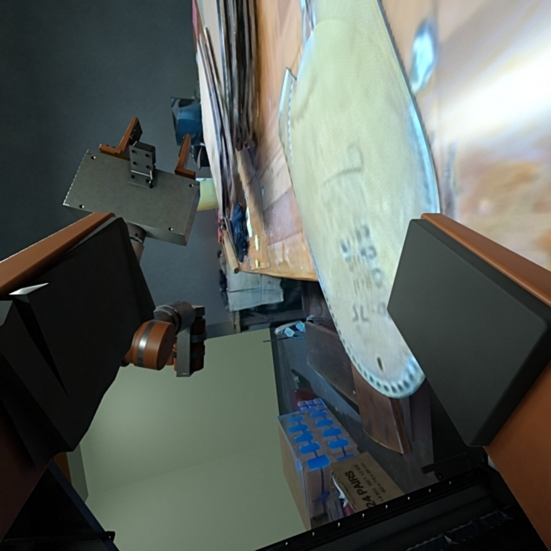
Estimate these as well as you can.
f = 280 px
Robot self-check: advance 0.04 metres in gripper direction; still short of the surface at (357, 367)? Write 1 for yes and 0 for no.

1

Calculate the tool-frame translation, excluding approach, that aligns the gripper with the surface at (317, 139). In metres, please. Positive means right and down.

(+0.039, -0.011)

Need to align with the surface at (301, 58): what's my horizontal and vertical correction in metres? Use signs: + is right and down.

(+0.029, -0.067)

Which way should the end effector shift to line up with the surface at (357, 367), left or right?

right

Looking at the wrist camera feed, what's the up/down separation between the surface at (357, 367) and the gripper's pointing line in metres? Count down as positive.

+0.131

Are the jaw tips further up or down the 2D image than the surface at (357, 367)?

up

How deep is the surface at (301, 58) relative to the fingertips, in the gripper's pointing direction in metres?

0.232

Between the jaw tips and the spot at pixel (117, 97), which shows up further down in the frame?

the jaw tips

